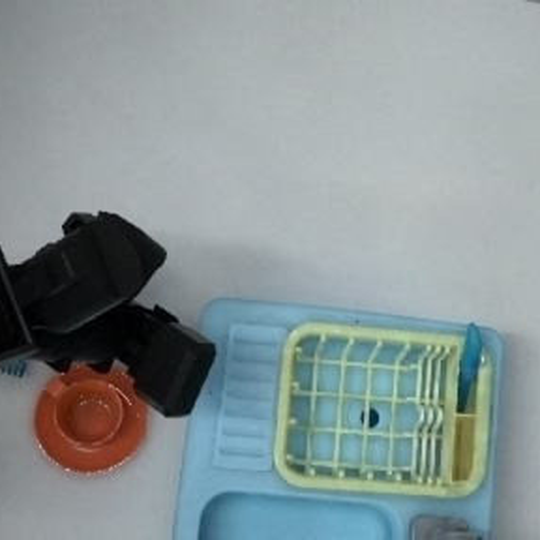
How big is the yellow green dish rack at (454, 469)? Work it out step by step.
Physical size ≈ 18.4 cm
Edges: (277, 402), (489, 417)
Apparent size = √((489 - 277)² + (417 - 402)²) = 213 px
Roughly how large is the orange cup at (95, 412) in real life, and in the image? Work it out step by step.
Physical size ≈ 5.9 cm
Edges: (54, 410), (123, 414)
Apparent size = √((123 - 54)² + (414 - 410)²) = 69 px
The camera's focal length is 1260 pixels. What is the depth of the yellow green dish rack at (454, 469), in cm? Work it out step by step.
Distance = focal length · physical size / apparent size = 1260 · 18.4 / 213 = 108.8 cm
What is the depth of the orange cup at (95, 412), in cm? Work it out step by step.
Distance = focal length · physical size / apparent size = 1260 · 5.9 / 69 = 107.7 cm
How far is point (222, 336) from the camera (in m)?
1.079
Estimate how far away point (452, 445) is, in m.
1.090
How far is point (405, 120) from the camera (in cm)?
125.8
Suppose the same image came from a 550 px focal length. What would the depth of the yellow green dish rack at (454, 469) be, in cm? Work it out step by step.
Distance = focal length · physical size / apparent size = 550 · 18.4 / 213 = 47.5 cm
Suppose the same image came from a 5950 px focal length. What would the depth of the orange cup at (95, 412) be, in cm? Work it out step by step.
Distance = focal length · physical size / apparent size = 5950 · 5.9 / 69 = 508.8 cm
